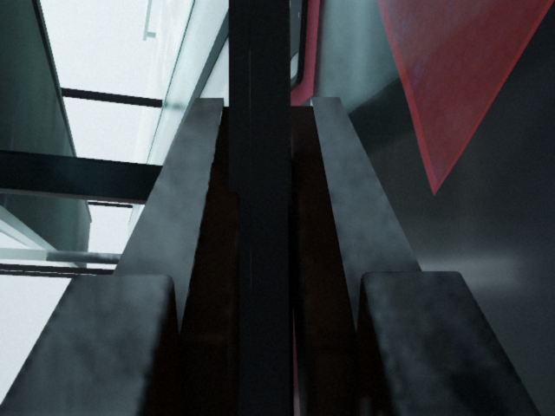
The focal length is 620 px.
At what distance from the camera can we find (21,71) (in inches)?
63.29

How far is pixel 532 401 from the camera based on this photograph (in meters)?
0.029

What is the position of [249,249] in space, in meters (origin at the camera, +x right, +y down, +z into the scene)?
(-0.003, 0.004, 0.058)

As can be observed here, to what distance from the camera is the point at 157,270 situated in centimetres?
4.6

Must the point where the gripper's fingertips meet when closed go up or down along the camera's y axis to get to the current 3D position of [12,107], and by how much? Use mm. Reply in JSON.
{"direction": "up", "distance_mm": 241}

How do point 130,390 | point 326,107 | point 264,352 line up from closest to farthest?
1. point 130,390
2. point 264,352
3. point 326,107

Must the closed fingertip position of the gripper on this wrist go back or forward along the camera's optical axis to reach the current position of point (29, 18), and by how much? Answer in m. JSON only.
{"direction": "forward", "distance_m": 1.578}

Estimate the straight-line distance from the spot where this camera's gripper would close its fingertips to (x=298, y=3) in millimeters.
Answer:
526

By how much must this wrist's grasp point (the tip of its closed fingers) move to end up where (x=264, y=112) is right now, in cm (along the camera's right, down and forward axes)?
(0.0, -0.2, -2.5)

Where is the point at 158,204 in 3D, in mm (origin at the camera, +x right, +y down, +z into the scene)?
(-11, 0, 56)

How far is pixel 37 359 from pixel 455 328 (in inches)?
0.85

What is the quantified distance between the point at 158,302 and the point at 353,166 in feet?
0.107

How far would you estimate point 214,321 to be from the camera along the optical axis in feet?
0.138

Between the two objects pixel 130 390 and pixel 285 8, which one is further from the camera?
pixel 285 8

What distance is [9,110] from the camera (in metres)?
1.493

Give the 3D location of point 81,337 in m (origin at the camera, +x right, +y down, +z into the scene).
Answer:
(-0.010, 0.007, 0.032)

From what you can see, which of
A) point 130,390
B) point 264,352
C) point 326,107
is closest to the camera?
point 130,390

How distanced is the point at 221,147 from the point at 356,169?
0.016 m

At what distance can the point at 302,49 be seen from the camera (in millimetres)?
560

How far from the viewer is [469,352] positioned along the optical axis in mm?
32

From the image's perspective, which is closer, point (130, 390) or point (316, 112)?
point (130, 390)

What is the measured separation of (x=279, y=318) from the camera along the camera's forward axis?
0.058 m

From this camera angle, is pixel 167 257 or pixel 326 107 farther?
pixel 326 107

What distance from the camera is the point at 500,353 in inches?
1.24

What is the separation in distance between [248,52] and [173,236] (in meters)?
0.020
